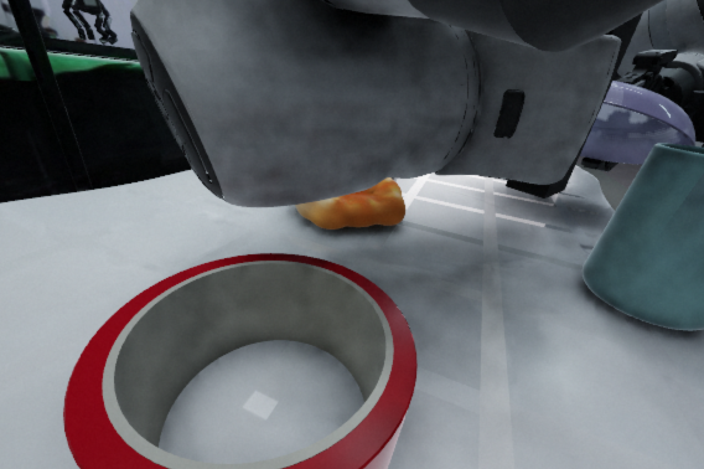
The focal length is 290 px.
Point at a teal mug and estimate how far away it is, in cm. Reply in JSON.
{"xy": [668, 252], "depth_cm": 16.5}
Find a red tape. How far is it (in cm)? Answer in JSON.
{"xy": [182, 341], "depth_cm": 11.4}
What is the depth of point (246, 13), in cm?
9.5
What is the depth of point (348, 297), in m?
0.119
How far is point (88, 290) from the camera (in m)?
0.165
